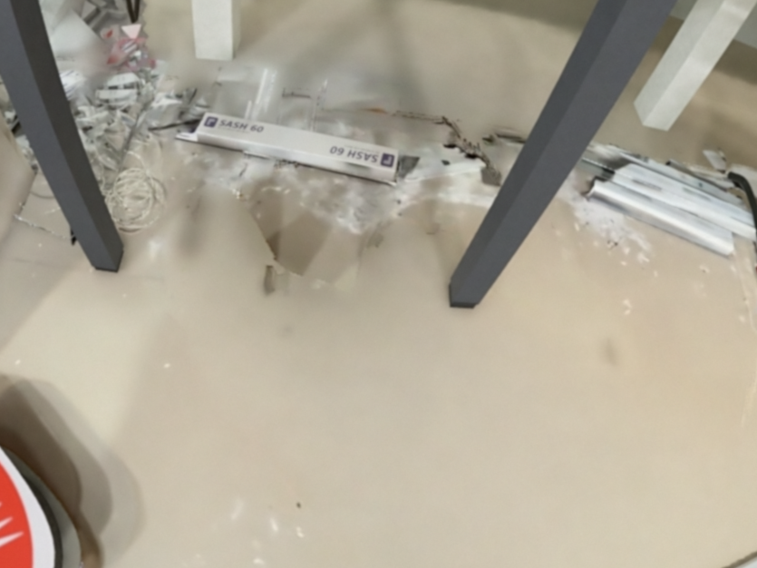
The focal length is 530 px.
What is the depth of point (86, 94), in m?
0.84
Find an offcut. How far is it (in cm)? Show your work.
Location: (250, 131)
Endpoints: (199, 124), (396, 165)
Size in pixels = √((396 − 199)² + (165 − 124)²) = 201 px
Actual size ≈ 35.1 cm
Distance from the camera = focal length × actual size ÷ size in pixels = 530 × 35.1 ÷ 201 = 92.6 cm
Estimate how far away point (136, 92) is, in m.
0.88
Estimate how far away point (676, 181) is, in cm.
102.0
